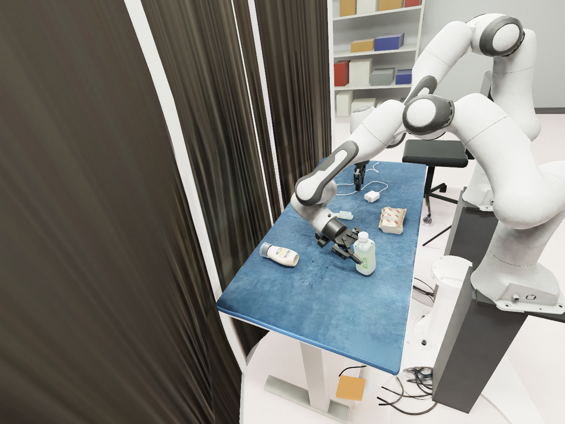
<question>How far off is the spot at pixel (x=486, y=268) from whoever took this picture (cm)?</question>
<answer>The depth is 82.5 centimetres.</answer>
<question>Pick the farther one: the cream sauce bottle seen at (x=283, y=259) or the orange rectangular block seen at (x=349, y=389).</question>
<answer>That's the orange rectangular block.</answer>
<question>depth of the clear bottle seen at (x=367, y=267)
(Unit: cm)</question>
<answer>Around 93.5 centimetres.</answer>
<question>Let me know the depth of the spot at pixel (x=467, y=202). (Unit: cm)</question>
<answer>The depth is 121.3 centimetres.</answer>
